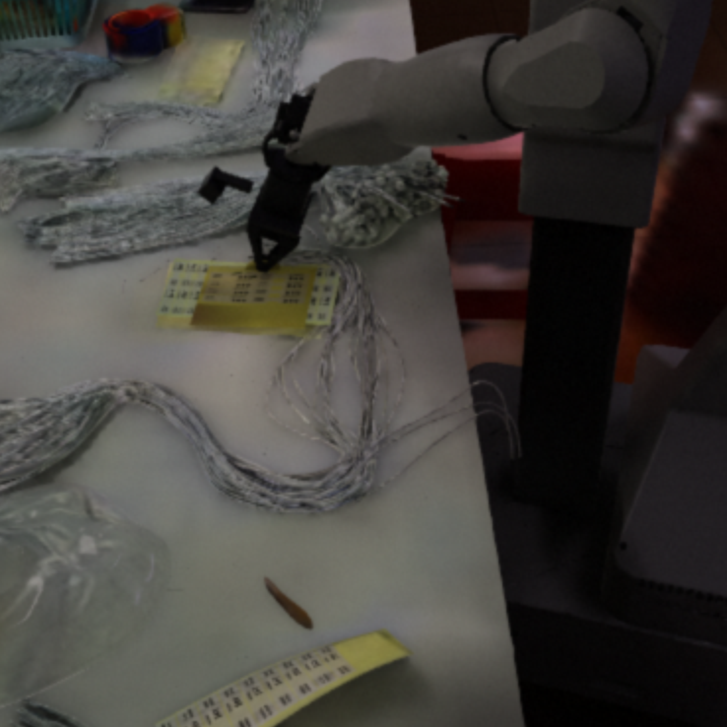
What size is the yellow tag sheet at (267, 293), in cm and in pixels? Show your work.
Actual size ≈ 14.2 cm
Endpoints: (201, 292), (311, 295)
Apparent size = √((311 - 201)² + (295 - 292)²) = 110 px
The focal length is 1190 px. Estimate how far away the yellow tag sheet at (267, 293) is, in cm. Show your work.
Depth = focal length · actual size / apparent size = 1190 · 14.2 / 110 = 153.6 cm
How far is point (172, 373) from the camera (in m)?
1.428
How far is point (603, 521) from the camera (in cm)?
180.6
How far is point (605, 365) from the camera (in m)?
1.627
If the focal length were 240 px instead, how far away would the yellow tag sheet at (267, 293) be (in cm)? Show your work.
Depth = focal length · actual size / apparent size = 240 · 14.2 / 110 = 31.0 cm
